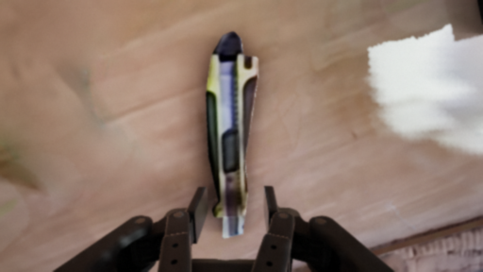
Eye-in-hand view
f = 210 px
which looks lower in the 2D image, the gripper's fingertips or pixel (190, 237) Pixel (190, 237).
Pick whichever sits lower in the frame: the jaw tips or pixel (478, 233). Pixel (478, 233).
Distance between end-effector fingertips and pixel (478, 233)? 23.0 centimetres.
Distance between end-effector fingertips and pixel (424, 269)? 19.6 centimetres.
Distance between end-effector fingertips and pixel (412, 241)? 17.5 centimetres.
